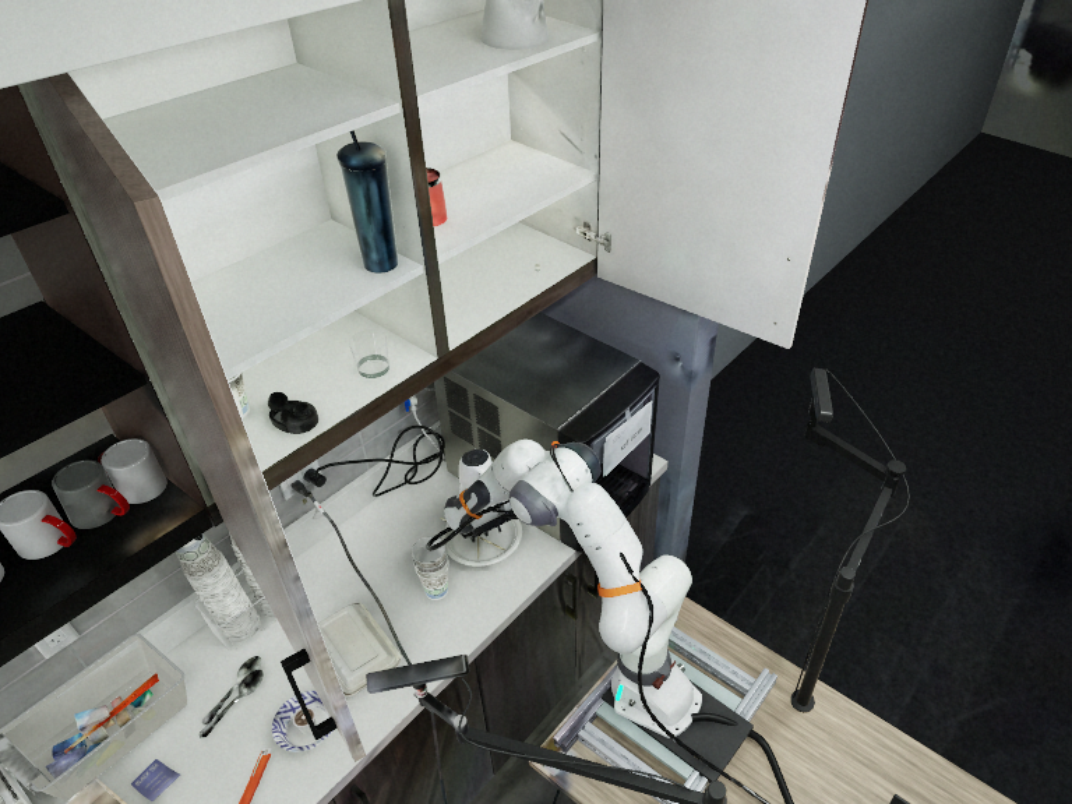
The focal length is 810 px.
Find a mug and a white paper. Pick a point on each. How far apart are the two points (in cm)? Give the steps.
Mug: at (90, 493), depth: about 143.8 cm
White paper: at (639, 422), depth: about 221.9 cm
Gap in the image plane: about 98.2 cm
Depth gap = 221.9 - 143.8 = 78.1 cm
Straight-line distance = sqrt(gap in the image plane^2 + depth gap^2) = sqrt(98.2^2 + 78.1^2) = 125.5 cm
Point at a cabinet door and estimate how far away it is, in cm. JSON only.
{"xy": [720, 101], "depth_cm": 181.1}
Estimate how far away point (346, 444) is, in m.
2.252
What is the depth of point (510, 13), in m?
1.715
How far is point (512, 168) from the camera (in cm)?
210.8
